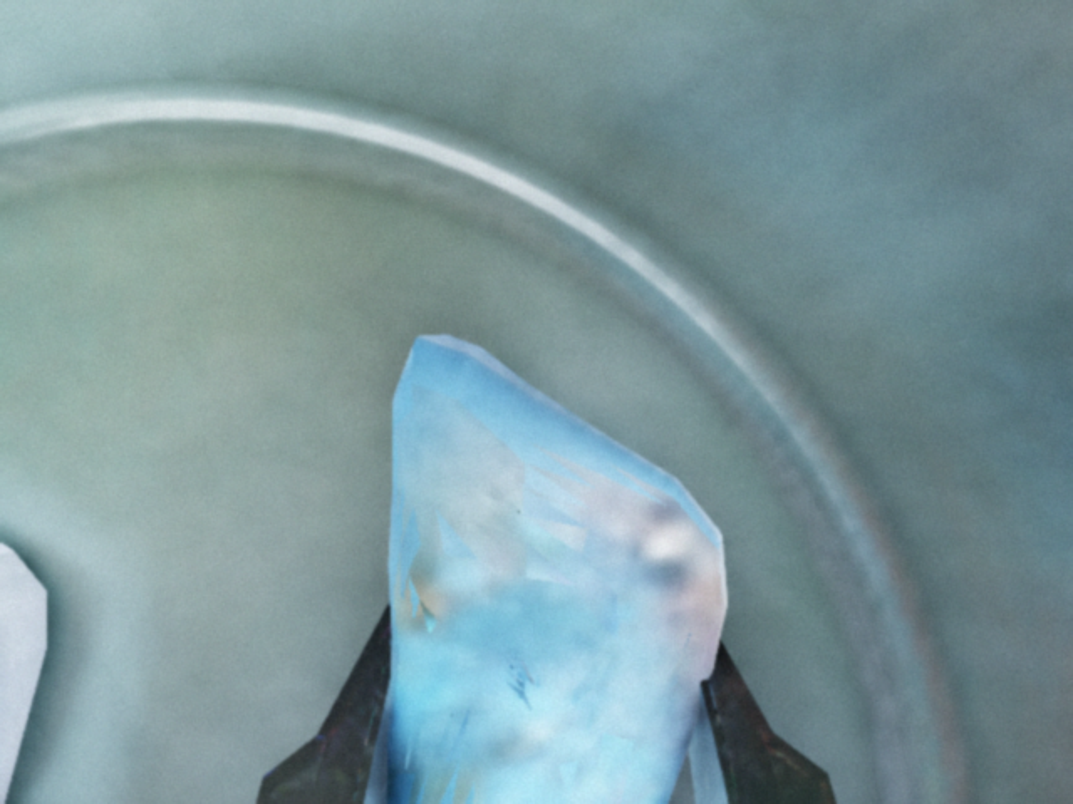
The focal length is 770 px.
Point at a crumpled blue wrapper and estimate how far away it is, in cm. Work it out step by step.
Location: (544, 583)
Edges: (389, 569), (725, 573)
Size in the image = √((725 - 389)² + (573 - 569)²) = 336 px
Physical size ≈ 4.3 cm
Depth = focal length × physical size / size in the image = 770 × 4.3 / 336 = 9.9 cm
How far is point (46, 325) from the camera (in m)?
0.159
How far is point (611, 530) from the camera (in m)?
0.101
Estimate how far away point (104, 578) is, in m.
0.157
